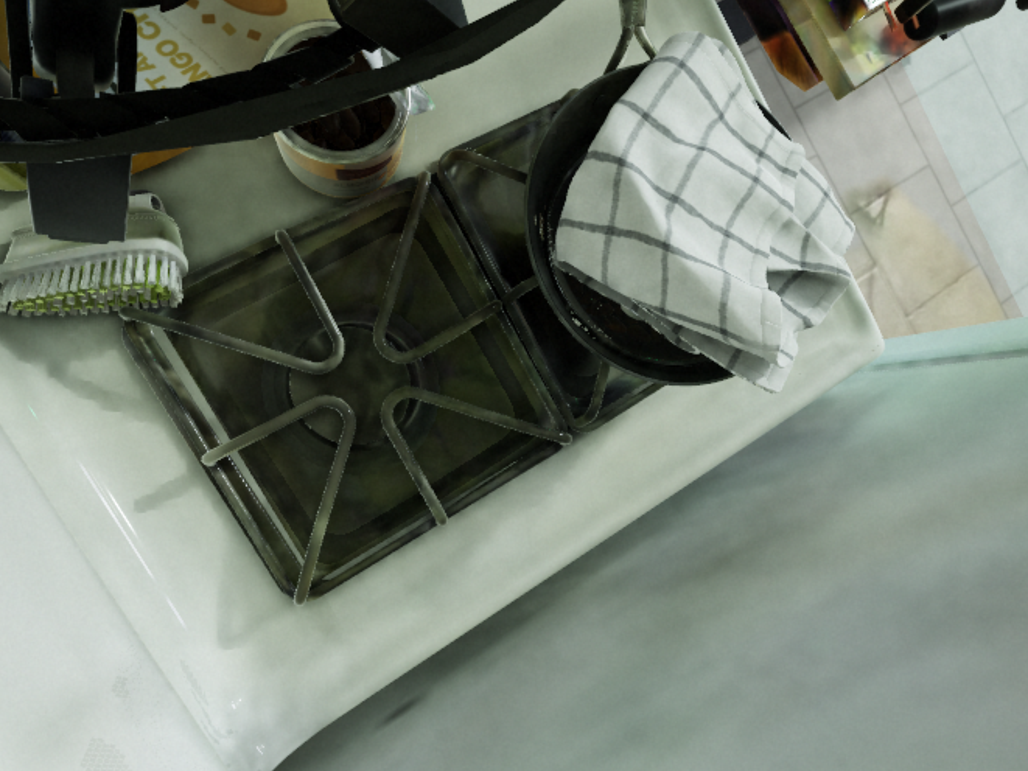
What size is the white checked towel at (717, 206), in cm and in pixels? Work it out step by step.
Real span ≈ 17.5 cm
Endpoints: (599, 130), (845, 288)
Span in pixels = sqrt((845 - 599)^2 + (288 - 130)^2) = 292 px
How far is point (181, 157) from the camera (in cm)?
40.4
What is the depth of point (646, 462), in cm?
46.6
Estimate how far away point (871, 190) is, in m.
1.640
